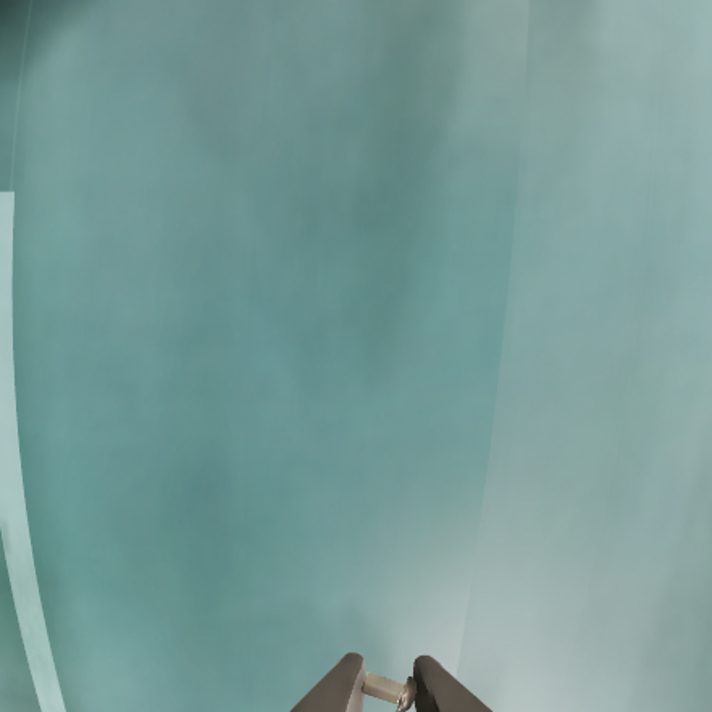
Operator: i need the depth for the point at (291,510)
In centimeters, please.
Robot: 17.8 cm
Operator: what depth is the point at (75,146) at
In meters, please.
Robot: 0.159 m
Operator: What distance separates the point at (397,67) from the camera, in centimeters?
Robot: 15.1 cm
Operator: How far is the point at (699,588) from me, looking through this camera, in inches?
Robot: 7.0 in
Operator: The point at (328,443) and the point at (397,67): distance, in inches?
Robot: 4.0 in
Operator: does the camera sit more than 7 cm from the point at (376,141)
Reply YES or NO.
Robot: YES
